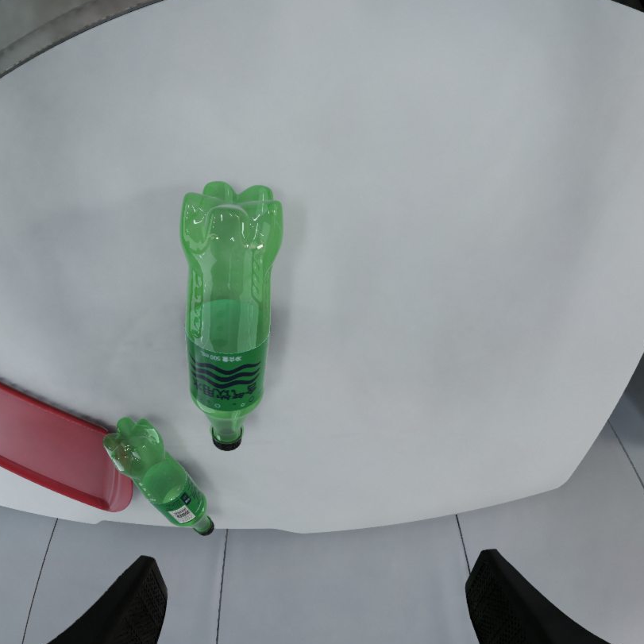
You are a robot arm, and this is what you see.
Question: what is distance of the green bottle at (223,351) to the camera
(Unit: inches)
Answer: 9.5 inches

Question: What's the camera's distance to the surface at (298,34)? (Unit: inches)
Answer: 7.1 inches

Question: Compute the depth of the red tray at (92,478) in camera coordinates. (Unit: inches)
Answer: 18.2 inches

